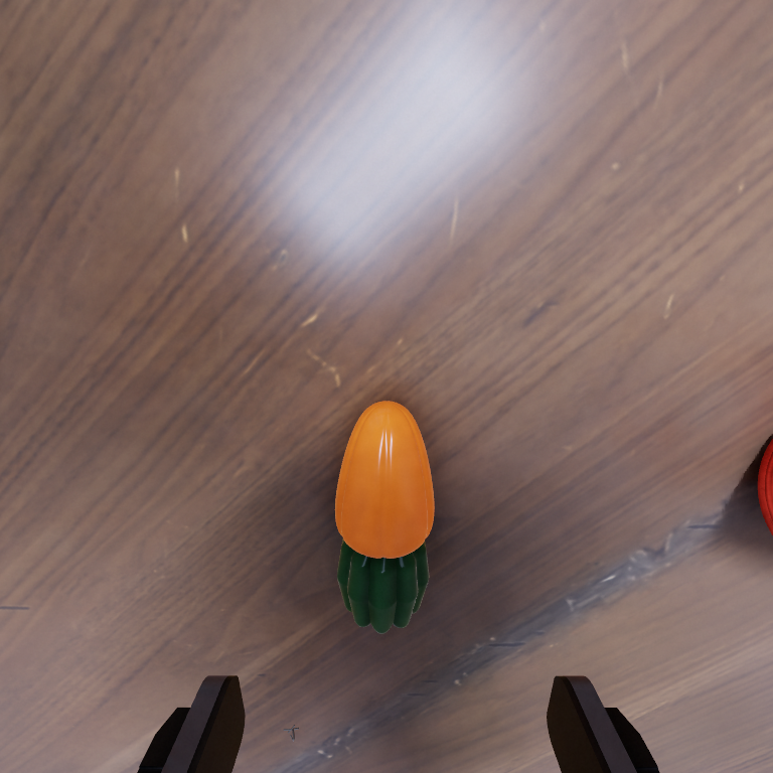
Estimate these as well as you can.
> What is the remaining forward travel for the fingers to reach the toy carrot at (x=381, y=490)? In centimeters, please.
3.7 centimeters
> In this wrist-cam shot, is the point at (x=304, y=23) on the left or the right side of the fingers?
Left
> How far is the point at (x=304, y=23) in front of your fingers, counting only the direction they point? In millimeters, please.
73 millimeters
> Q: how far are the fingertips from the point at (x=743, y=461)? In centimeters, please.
17.2 centimeters
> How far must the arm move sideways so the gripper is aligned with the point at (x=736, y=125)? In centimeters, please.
11.3 centimeters to the right
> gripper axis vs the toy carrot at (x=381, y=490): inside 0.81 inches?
No
